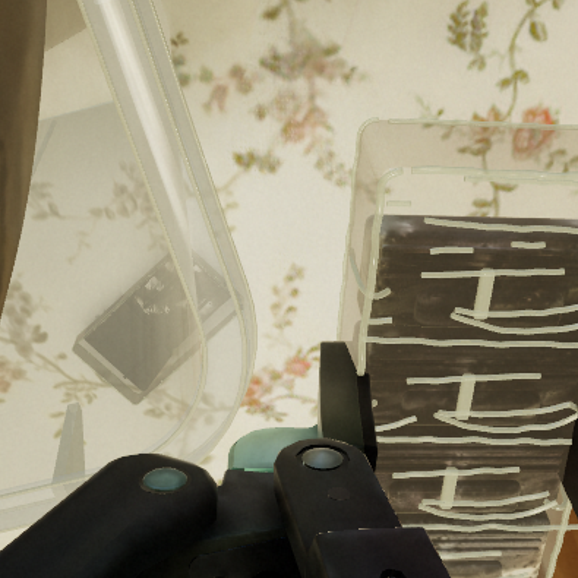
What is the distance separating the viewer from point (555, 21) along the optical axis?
454mm

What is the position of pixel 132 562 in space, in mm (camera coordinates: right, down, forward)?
(-16, 28, 107)

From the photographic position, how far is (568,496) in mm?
162

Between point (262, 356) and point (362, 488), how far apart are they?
1.293 ft

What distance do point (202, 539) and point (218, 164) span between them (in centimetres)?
37.0

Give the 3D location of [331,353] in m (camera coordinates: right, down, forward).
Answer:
(0.006, 0.010, 0.159)

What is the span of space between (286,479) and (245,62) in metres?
0.366

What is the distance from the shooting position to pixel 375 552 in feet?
0.323

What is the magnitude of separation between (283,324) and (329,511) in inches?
15.46

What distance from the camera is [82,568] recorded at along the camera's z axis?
10.1 cm

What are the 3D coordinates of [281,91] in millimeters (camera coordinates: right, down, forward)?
(-3, -88, 469)

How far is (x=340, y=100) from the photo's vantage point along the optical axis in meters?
0.473

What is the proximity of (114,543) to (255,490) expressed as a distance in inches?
0.98

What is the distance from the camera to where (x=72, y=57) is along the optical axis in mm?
455

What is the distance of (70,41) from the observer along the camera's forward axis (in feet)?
1.494

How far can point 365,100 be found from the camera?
0.473 metres

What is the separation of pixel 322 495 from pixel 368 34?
372 mm

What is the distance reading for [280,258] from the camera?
1.619 feet
